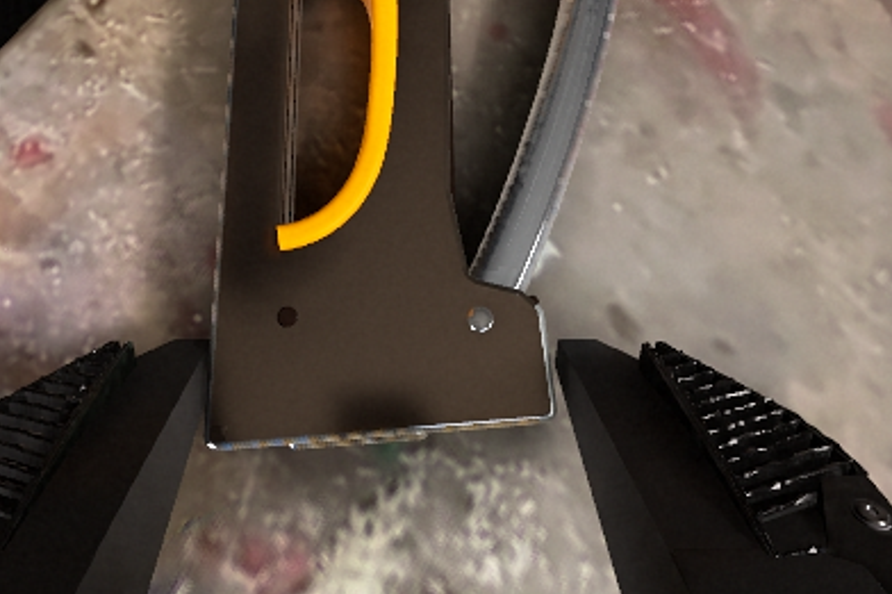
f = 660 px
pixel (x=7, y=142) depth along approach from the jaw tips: 2.6 cm
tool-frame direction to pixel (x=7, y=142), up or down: up
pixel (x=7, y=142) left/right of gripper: left
